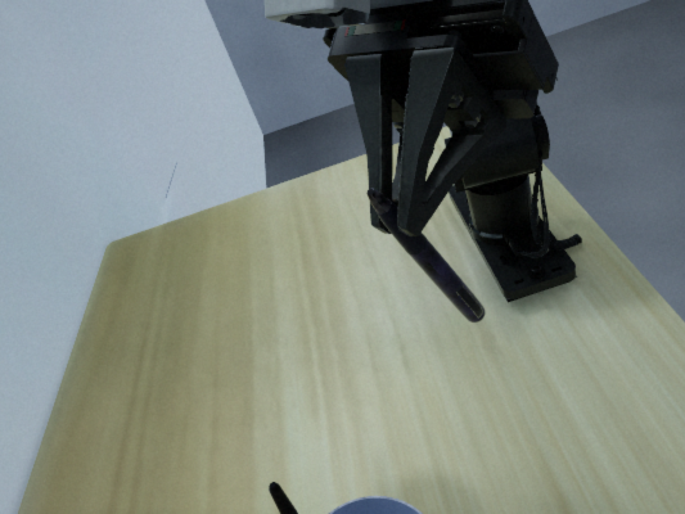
Tell me the distance from the viewpoint to the dark blue pen @ <419, 246>.
a. 291 mm
b. 589 mm
Answer: a. 291 mm
Judging from the image, how far is the black pen @ <279, 501> from the dark blue pen @ <419, 246>?
a. 281 mm
b. 147 mm
Answer: b. 147 mm
camera to point <419, 59> distance pls
a. 420 mm
b. 257 mm
Answer: b. 257 mm
Determine the distance from point <386, 103> to point <454, 150>.
a. 43 mm
b. 22 mm
Answer: a. 43 mm
From this vantage point, how far off is the black pen @ <279, 501>?
a. 302 mm
b. 186 mm
Answer: a. 302 mm
What depth would a depth sensor at the camera report for point <357, 53>?
a. 154 mm
b. 85 mm
c. 47 mm
d. 279 mm
Answer: d. 279 mm
